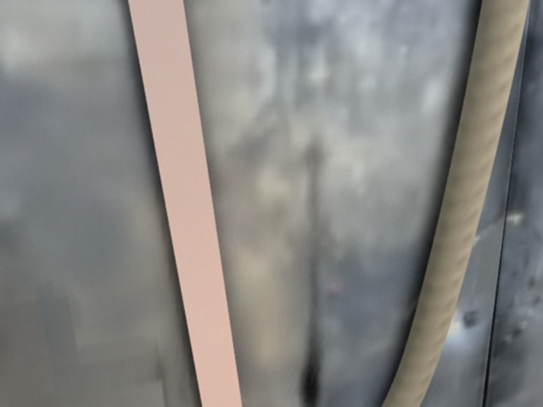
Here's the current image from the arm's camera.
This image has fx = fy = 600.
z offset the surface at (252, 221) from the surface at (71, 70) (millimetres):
30
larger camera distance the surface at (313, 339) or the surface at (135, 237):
surface at (313, 339)
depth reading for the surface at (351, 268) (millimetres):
196
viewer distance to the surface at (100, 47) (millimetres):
148
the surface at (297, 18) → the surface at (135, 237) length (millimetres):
75
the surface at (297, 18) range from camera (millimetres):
158
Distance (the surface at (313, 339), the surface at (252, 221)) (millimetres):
51
